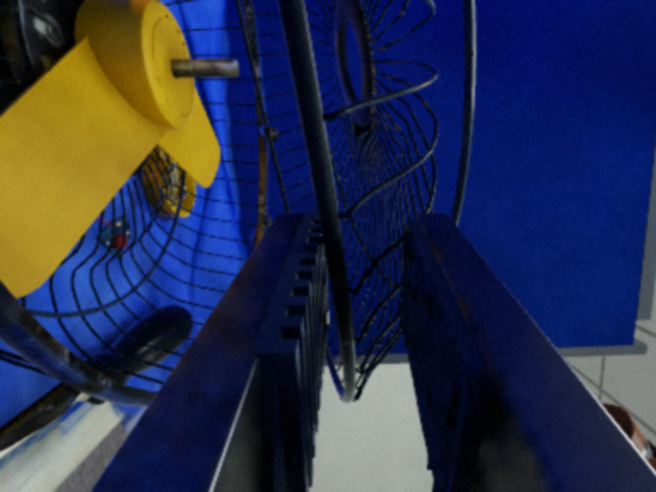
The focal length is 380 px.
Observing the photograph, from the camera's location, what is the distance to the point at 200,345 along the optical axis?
0.036m

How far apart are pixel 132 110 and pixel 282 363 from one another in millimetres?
161

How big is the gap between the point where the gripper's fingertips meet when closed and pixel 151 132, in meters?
0.135

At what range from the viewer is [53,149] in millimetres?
128

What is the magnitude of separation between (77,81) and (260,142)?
0.174 m

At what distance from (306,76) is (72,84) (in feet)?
0.433

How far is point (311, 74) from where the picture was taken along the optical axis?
0.150ft

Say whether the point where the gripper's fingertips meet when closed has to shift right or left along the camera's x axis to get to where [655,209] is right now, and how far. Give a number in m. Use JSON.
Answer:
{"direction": "right", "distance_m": 0.419}

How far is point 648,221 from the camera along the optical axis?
0.458 m

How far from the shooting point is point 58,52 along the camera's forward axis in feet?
0.485

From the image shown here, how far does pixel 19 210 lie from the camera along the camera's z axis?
0.115 meters

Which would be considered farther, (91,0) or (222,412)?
(91,0)

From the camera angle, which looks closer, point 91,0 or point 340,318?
point 340,318

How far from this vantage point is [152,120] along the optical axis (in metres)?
0.169

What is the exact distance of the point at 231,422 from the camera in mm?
28

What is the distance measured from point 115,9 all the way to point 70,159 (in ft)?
0.215

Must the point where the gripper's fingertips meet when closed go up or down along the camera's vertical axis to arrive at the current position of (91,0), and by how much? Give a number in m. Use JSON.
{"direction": "up", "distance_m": 0.101}

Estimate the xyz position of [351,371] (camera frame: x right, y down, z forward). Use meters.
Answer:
(0.005, 0.028, 0.083)

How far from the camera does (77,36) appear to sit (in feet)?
0.493

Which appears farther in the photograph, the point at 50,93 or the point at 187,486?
the point at 50,93

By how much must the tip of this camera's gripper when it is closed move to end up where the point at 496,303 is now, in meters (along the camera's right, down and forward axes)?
(0.012, 0.001, -0.034)

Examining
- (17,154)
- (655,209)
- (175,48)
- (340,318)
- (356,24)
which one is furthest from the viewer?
(655,209)

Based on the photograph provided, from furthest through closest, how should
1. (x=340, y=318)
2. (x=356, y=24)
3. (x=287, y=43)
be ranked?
(x=356, y=24), (x=340, y=318), (x=287, y=43)

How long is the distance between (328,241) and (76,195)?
112mm

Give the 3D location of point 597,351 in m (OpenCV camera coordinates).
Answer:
(0.372, 0.145, 0.490)

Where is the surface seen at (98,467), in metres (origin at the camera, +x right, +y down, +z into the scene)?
(-0.817, 0.797, 1.440)

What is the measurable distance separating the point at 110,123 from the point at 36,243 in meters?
0.056
